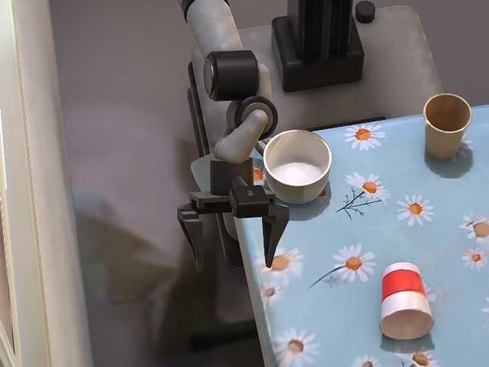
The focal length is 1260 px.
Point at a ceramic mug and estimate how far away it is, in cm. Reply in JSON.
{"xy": [305, 160], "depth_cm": 198.7}
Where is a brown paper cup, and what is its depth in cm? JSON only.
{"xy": [442, 137], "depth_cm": 192.9}
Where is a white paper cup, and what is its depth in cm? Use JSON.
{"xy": [396, 304], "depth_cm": 177.9}
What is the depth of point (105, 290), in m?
2.45
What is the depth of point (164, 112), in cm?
267.5
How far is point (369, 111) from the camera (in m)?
2.43
